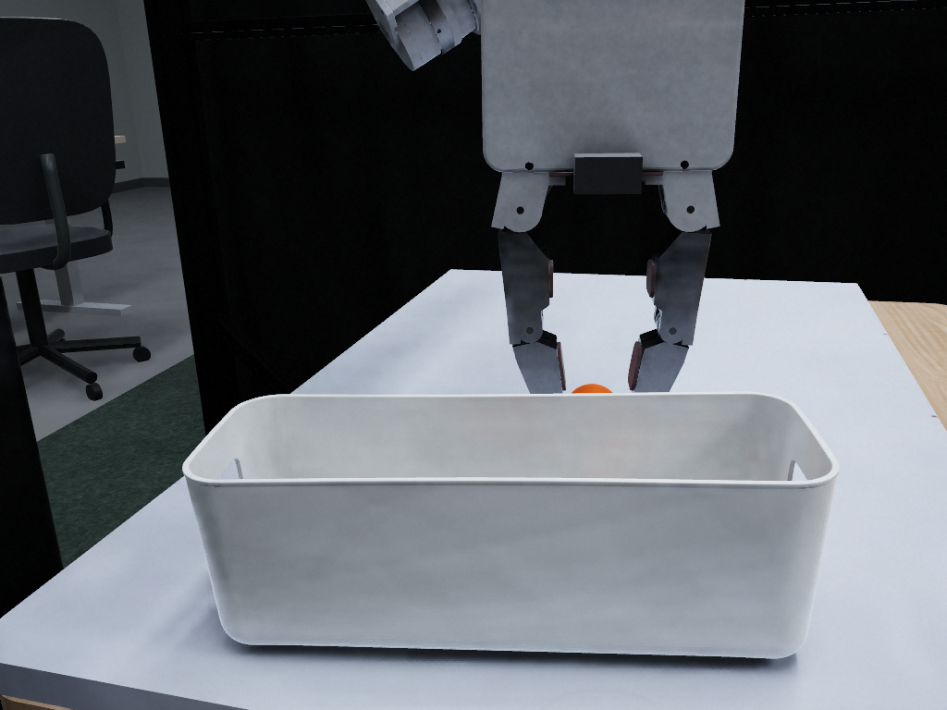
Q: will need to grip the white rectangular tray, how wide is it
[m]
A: About 0.125 metres.
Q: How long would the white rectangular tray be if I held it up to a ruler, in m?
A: About 0.262 metres.
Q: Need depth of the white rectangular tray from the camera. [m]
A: About 0.357 metres.
